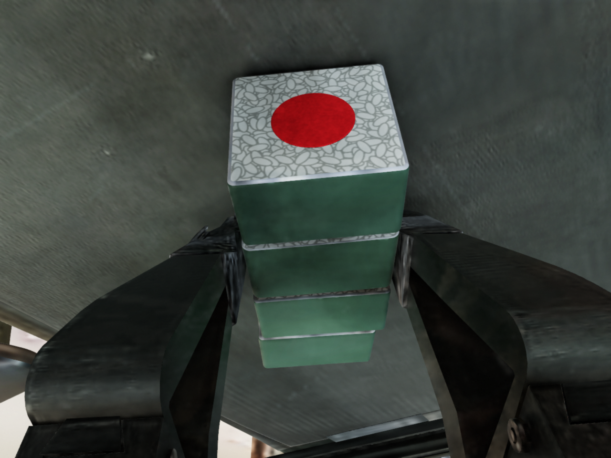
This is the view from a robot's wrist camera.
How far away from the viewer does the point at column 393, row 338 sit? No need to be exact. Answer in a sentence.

From the viewpoint of this photo, the point at column 393, row 338 is 24 centimeters away.

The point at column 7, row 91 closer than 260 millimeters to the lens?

Yes.

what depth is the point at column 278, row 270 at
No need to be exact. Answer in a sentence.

The range from the camera to the point at column 278, row 270 is 12 centimeters.

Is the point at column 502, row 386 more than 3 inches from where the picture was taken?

Yes.

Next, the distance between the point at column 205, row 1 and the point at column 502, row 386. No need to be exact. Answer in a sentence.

distance from the point at column 205, row 1 to the point at column 502, row 386 is roughly 11 centimeters

